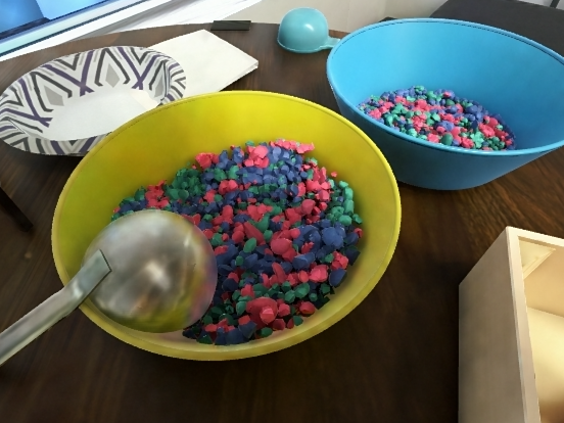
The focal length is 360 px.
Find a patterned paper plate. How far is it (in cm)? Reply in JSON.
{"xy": [92, 82], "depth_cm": 37.0}
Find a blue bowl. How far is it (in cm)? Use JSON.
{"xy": [460, 62], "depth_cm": 31.8}
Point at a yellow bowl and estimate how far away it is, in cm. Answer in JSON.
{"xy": [178, 122], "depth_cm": 24.6}
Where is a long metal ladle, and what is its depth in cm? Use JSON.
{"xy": [152, 254], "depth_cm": 14.7}
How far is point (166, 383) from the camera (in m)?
0.186
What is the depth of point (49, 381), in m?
0.189
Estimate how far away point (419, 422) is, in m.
0.172
